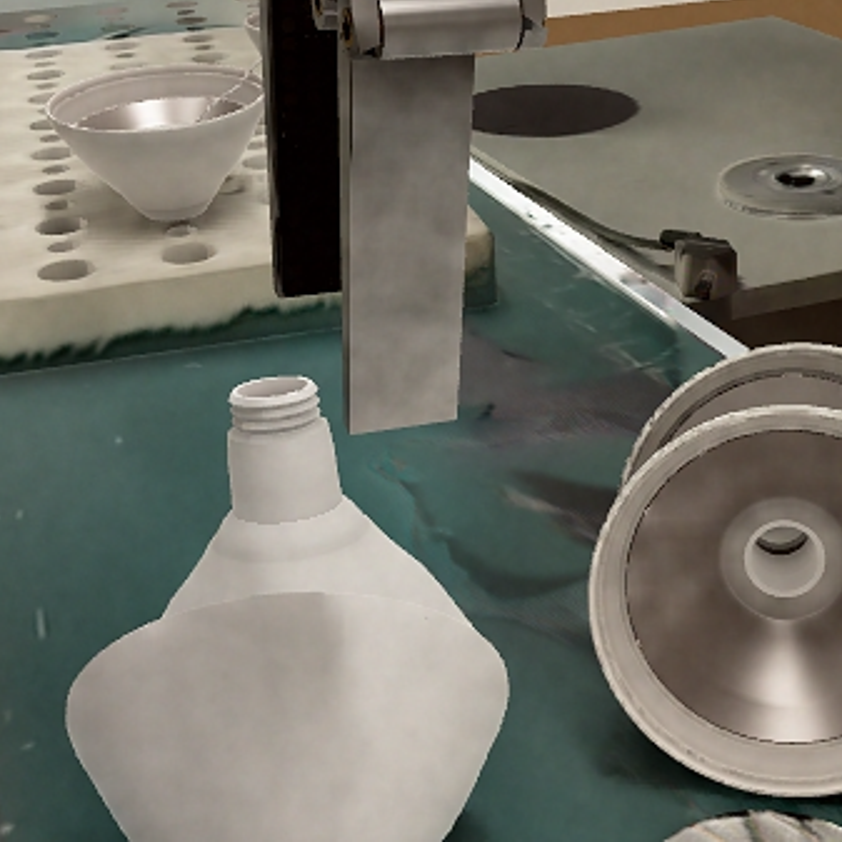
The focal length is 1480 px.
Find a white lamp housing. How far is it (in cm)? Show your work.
Location: (171, 168)
Opposite edges: (78, 155), (254, 130)
Apparent size = √((254 - 78)² + (155 - 130)²) = 178 px
Actual size ≈ 9.2 cm
Depth = focal length × actual size / apparent size = 1480 × 9.2 / 178 = 76.5 cm
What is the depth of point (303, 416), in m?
0.45
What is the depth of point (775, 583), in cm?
49.3
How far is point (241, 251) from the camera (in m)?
0.77
